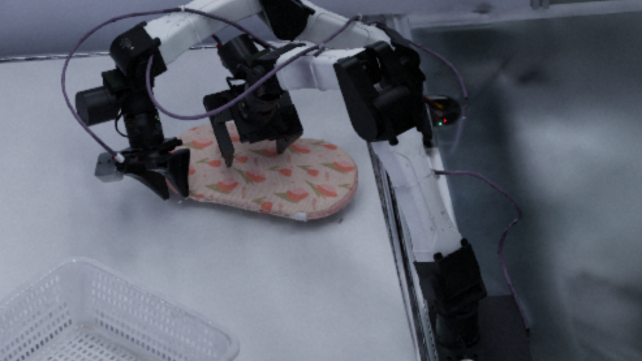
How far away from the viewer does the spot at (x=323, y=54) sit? 352 centimeters
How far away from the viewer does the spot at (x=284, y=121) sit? 380 centimeters
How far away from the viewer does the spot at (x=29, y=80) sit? 415 centimeters
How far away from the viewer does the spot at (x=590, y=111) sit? 405 centimeters
